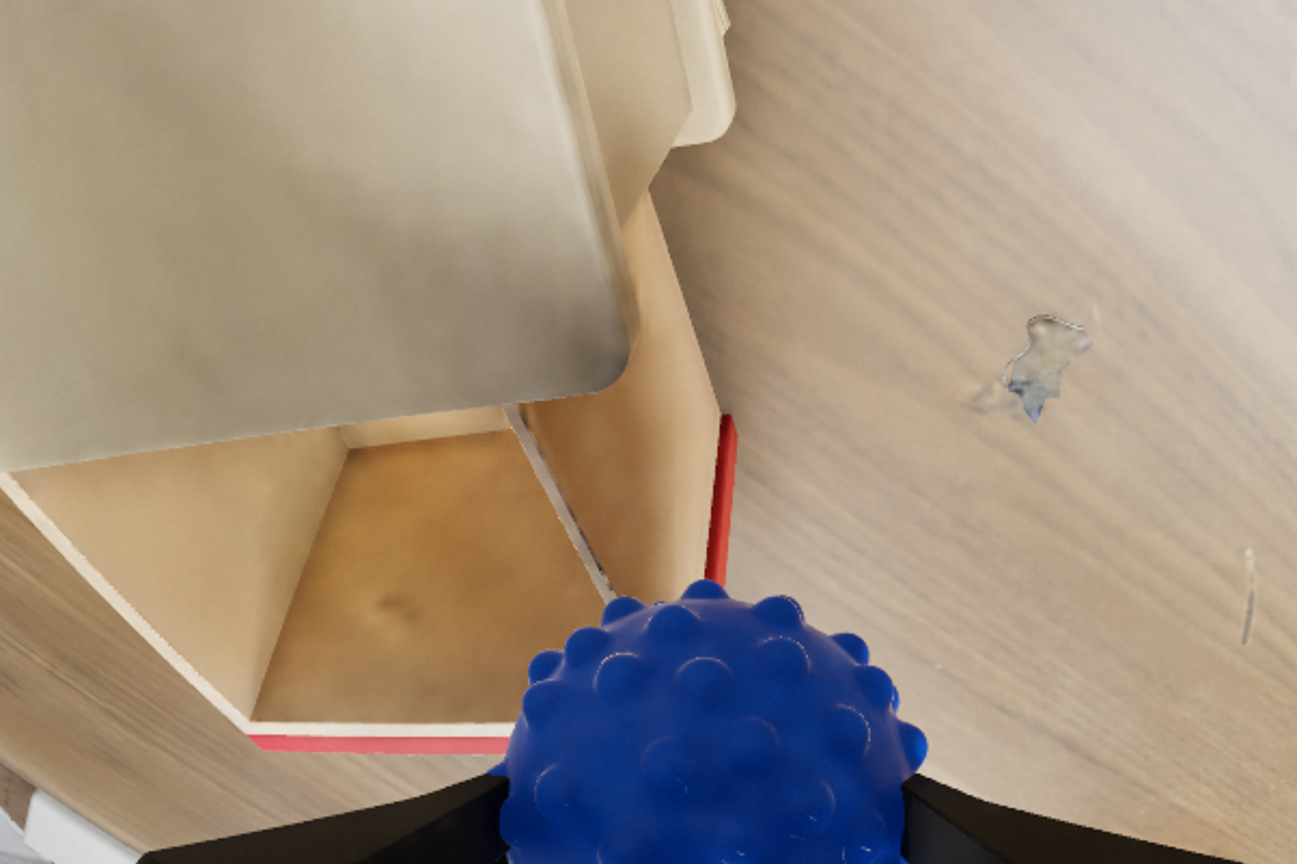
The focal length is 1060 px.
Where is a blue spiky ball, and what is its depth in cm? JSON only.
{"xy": [724, 824], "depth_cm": 11.3}
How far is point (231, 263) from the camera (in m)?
0.118
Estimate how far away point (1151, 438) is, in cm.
25.7
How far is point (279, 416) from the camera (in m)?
0.130
